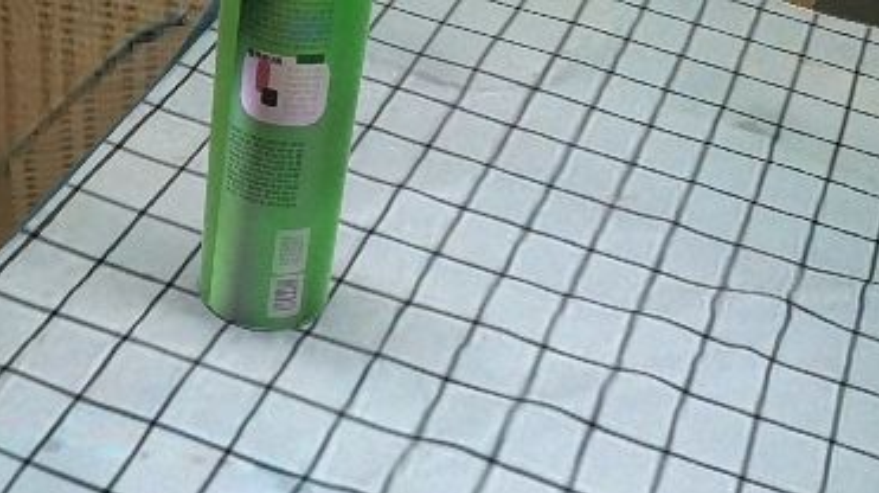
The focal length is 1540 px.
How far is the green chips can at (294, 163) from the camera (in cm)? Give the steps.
True size ~ 6.6 cm
Endpoints: (208, 157), (348, 168)
Size in pixels = sqrt((348 - 208)**2 + (168 - 157)**2) = 140 px
Depth = focal length * true size / size in pixels = 1540 * 6.6 / 140 = 72.6 cm
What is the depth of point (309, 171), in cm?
71.6
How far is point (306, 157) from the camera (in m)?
0.71
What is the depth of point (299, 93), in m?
0.68
